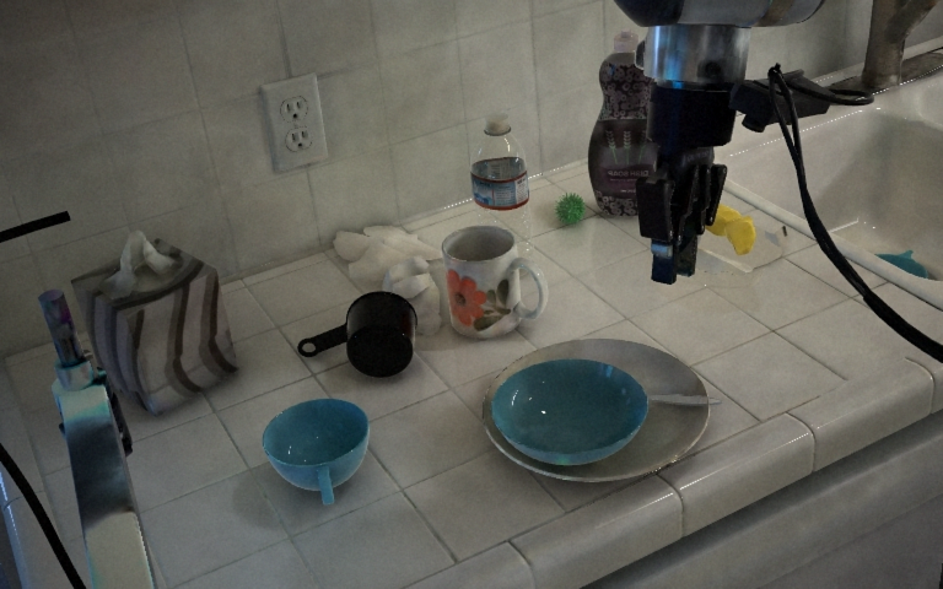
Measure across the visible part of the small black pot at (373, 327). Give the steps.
Physical size ~ 8.2 cm
Edges: (351, 364), (373, 292)
Size in the image = sqrt((373 - 351)**2 + (364 - 292)**2) = 75 px
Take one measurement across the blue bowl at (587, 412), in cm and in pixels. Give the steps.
Physical size ~ 14.6 cm
Edges: (491, 411), (648, 411)
Size in the image = 648 - 491 = 157 px
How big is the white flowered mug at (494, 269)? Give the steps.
Physical size ~ 12.4 cm
Edges: (488, 224), (503, 334)
Size in the image = sqrt((503 - 488)**2 + (334 - 224)**2) = 111 px
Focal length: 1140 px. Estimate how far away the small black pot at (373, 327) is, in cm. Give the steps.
Distance from the camera = focal length * physical size / size in the image = 1140 * 8.2 / 75 = 124.6 cm
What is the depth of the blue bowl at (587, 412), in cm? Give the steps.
Distance from the camera = focal length * physical size / size in the image = 1140 * 14.6 / 157 = 106.0 cm
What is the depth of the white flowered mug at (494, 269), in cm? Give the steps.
Distance from the camera = focal length * physical size / size in the image = 1140 * 12.4 / 111 = 127.4 cm
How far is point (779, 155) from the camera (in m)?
1.643
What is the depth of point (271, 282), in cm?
140.9
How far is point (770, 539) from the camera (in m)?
1.104
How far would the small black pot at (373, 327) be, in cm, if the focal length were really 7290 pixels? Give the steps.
Distance from the camera = focal length * physical size / size in the image = 7290 * 8.2 / 75 = 797.0 cm
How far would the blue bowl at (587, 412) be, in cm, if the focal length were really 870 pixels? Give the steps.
Distance from the camera = focal length * physical size / size in the image = 870 * 14.6 / 157 = 80.9 cm
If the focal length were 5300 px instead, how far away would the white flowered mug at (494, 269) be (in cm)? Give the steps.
Distance from the camera = focal length * physical size / size in the image = 5300 * 12.4 / 111 = 592.1 cm
